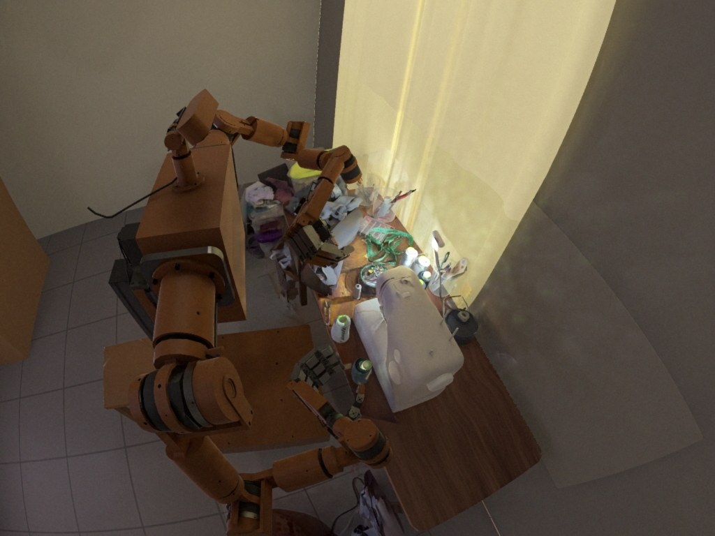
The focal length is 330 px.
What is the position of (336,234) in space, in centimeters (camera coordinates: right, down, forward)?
(-8.5, -13.3, 130.9)

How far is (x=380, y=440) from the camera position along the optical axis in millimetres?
554

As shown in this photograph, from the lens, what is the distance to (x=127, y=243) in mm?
611

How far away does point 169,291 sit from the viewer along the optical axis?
46.6 centimetres

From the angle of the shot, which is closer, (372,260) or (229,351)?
(372,260)

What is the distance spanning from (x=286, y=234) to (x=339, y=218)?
1.814 feet

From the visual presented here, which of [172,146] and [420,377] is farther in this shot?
[420,377]

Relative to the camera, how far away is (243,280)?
763 millimetres

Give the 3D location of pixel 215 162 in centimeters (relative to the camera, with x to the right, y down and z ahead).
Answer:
(-30.6, -22.8, 63.6)

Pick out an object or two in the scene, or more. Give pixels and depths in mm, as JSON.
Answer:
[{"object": "white sewing machine", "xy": [403, 368], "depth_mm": 773}, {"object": "clear plastic pen cup", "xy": [378, 211], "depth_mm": 1442}, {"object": "white thread cone", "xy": [344, 325], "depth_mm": 993}, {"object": "gooseneck work lamp", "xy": [436, 242], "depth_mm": 1113}]

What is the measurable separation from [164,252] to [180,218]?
0.230 feet

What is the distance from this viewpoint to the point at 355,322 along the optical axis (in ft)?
3.622

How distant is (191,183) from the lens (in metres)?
0.566

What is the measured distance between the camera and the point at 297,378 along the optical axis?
820 mm

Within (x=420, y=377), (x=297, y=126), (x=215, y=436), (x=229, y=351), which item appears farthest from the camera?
(x=229, y=351)

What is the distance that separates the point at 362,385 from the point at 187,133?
74.3 centimetres

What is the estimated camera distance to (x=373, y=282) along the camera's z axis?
119.6 centimetres

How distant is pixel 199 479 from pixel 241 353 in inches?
43.69
